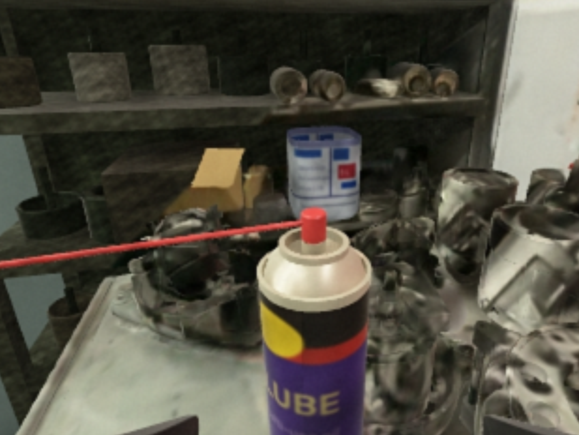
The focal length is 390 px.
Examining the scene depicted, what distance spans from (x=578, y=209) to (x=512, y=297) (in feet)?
0.503

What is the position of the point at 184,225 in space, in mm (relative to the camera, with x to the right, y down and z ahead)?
(-99, 7, 399)

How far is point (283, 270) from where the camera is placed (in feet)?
0.500

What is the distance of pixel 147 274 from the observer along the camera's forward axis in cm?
44.5

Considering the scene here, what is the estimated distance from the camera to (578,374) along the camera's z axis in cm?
18.5

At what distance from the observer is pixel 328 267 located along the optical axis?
0.488 ft

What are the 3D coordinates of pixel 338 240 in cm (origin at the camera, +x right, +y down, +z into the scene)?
(2.3, 0.9, 16.6)

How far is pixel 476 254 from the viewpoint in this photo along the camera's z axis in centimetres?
40.3

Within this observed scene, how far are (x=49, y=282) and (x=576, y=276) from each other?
1139 mm

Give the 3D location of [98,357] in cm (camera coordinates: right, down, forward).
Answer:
(-17.0, 12.7, 38.5)

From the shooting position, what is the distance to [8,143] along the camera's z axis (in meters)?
0.922

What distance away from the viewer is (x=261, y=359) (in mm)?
368

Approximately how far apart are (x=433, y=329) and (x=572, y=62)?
49.5 centimetres

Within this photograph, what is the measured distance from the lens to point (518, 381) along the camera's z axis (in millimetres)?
166

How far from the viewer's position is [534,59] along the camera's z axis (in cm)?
58.4
